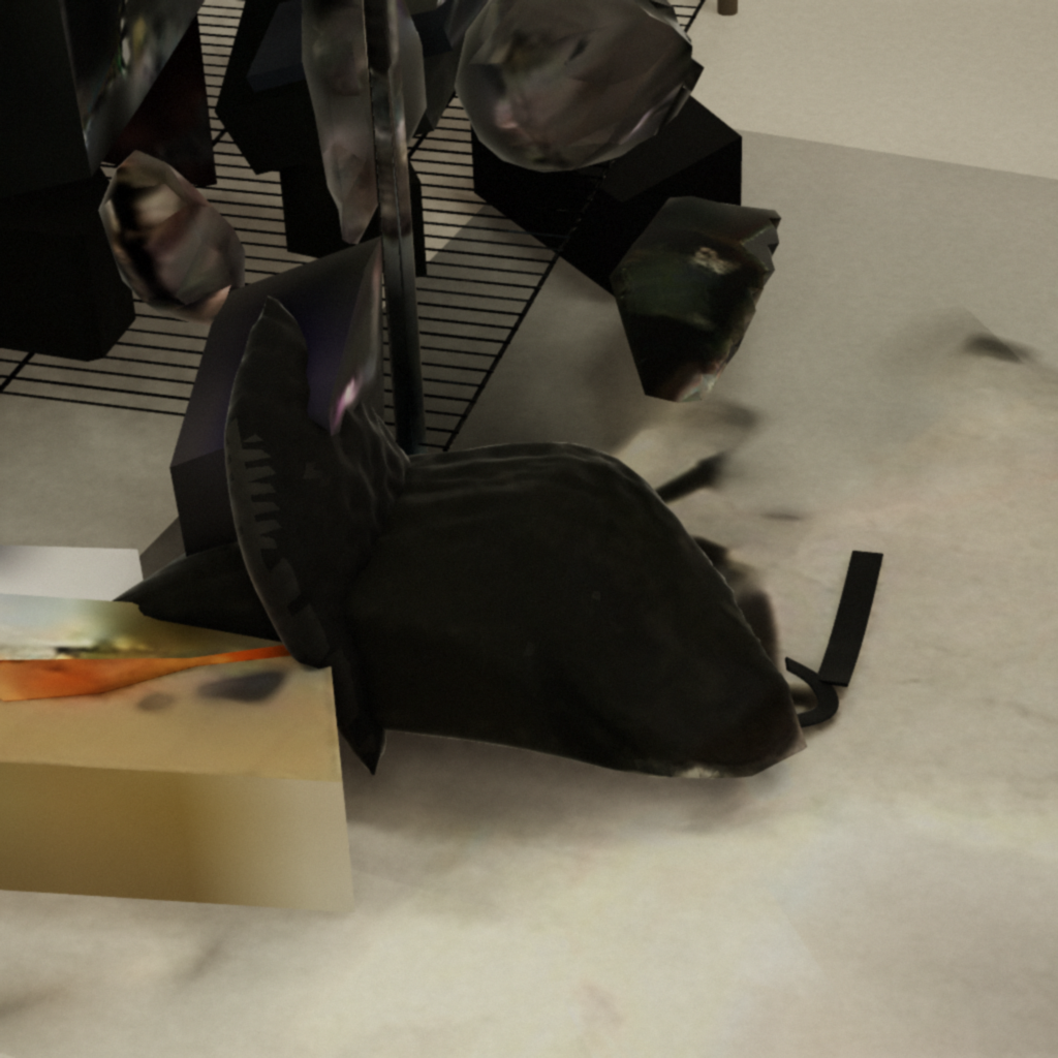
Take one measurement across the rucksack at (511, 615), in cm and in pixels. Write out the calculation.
Physical span ≈ 45.4 cm
Opposite edges: (229, 497), (804, 738)
Span in pixels = √((804 - 229)² + (738 - 497)²) = 623 px
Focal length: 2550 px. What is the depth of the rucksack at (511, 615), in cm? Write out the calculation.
Distance from the camera = focal length · physical span / span in pixels = 2550 · 45.4 / 623 = 185.8 cm
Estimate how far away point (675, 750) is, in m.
1.823
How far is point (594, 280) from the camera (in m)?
2.526
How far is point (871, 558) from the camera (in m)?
2.111
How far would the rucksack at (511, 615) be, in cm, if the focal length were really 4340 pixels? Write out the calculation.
Distance from the camera = focal length · physical span / span in pixels = 4340 · 45.4 / 623 = 316.3 cm
